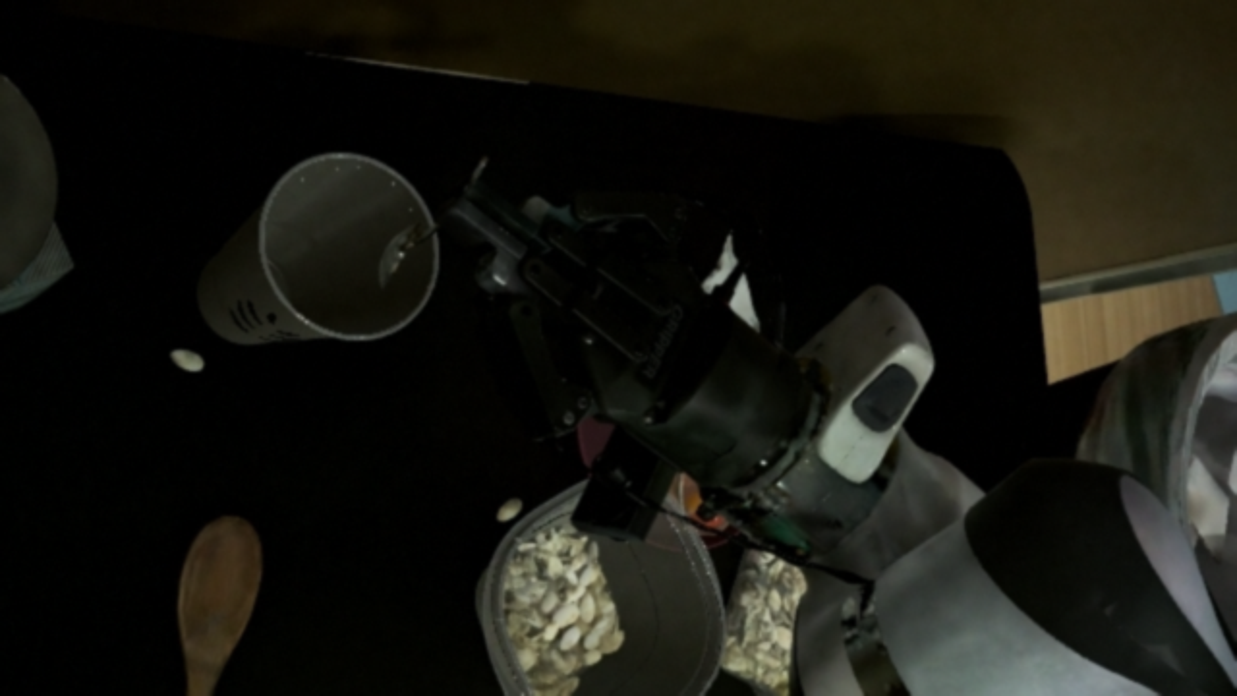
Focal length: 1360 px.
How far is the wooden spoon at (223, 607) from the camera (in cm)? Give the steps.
True size: about 4.5 cm
Opposite edges: (176, 599), (251, 613)
Size in pixels = sqrt((251 - 176)^2 + (613 - 599)^2) = 76 px
Distance from the camera = focal length * true size / size in pixels = 1360 * 4.5 / 76 = 80.5 cm
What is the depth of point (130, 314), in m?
0.80
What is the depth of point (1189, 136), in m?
1.24
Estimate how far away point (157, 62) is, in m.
0.83
